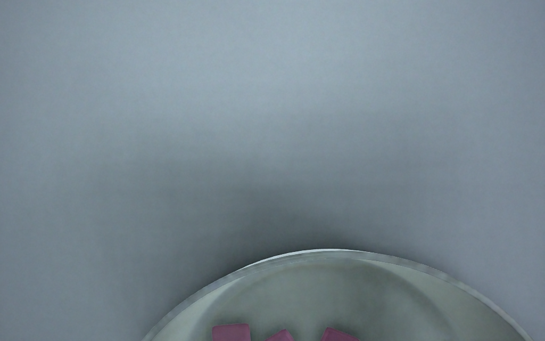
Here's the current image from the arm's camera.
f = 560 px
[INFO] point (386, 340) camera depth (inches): 7.0
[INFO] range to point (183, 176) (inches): 6.7
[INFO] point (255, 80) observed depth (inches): 6.5
